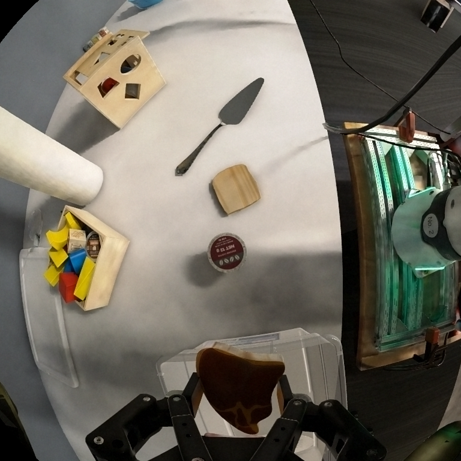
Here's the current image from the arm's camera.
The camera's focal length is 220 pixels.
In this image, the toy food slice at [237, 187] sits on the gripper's left.
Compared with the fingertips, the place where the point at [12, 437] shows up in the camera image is lower.
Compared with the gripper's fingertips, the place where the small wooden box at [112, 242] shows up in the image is higher.
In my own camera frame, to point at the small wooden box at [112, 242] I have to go up.
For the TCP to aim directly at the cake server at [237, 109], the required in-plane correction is 1.4 cm left and 35.3 cm up.
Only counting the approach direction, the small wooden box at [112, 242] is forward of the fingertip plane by 11.9 cm.
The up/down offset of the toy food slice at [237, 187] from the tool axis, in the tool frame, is 20.6 cm up.
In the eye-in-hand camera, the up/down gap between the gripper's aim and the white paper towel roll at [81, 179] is 22.8 cm up.
